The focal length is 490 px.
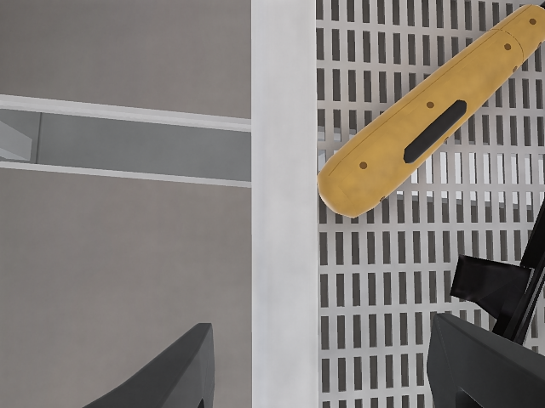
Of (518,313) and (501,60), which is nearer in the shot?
(518,313)

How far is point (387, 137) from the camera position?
0.199 meters

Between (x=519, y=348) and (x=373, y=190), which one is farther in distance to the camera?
(x=373, y=190)

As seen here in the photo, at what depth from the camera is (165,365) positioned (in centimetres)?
7.0

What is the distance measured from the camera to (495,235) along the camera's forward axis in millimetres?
234

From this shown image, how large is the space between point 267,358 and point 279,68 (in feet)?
0.205

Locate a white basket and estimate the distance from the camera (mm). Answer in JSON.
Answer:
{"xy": [285, 366], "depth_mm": 105}

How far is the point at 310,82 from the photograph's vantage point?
10.8 centimetres

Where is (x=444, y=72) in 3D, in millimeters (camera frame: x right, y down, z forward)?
(75, -57, 211)

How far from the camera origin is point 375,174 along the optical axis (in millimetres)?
196

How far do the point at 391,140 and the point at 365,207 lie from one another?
0.029 metres

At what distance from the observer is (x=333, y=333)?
21.7 cm

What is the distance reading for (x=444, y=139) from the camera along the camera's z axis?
0.211m

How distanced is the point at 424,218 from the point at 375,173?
0.047m

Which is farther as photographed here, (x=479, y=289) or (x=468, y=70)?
(x=468, y=70)

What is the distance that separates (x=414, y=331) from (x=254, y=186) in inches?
5.80

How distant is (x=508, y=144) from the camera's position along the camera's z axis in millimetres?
237

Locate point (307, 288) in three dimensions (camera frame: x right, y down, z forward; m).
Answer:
(0.008, 0.018, 0.106)
